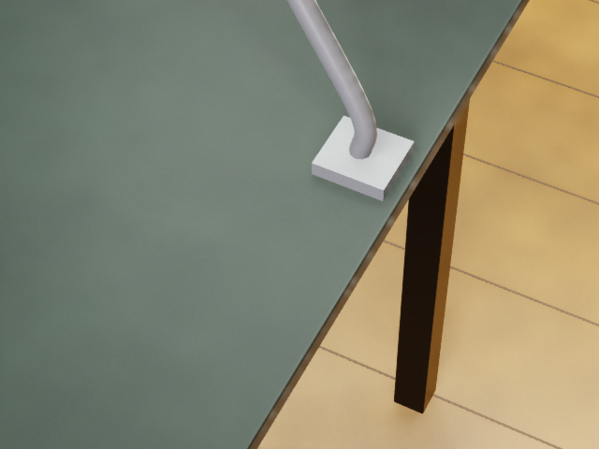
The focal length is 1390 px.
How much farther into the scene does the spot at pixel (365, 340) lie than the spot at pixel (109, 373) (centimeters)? Approximately 89.3 cm
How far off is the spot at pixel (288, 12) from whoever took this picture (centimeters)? Approximately 107.5 cm
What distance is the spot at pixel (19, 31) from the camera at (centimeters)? Approximately 106.6 cm
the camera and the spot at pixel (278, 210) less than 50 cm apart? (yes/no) No
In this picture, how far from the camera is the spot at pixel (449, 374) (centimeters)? Approximately 173.2 cm
